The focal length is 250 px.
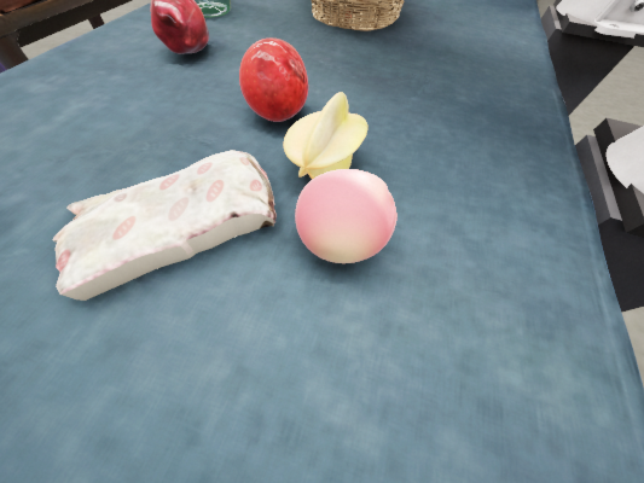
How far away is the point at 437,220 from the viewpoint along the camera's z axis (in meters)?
0.236

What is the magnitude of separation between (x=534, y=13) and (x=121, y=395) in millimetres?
887

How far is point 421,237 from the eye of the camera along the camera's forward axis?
225mm

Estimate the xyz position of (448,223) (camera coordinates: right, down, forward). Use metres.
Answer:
(0.115, -0.016, 0.235)

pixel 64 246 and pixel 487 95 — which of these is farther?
pixel 487 95

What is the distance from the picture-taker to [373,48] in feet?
1.359

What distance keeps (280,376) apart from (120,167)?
9.82 inches

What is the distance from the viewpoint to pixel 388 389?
0.162 m

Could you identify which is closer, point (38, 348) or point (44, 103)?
point (38, 348)

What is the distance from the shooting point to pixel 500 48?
0.441 meters

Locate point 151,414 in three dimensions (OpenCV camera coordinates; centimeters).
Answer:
(-10.0, 10.1, 14.6)

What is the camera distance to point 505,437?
0.153 metres

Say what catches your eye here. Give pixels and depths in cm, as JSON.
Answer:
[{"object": "white paper food package", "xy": [209, 209], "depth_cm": 18.6}, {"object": "dark red fruit", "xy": [180, 31], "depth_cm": 32.2}, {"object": "yellow fruit", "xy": [319, 138], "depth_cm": 19.9}, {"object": "pink peach", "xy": [335, 233], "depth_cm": 15.9}]

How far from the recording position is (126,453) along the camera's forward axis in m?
0.137

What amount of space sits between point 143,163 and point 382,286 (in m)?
0.258

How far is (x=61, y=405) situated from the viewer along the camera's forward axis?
0.477 feet

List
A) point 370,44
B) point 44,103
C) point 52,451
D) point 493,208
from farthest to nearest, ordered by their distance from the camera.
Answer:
point 370,44
point 44,103
point 493,208
point 52,451

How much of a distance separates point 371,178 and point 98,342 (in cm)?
21.0
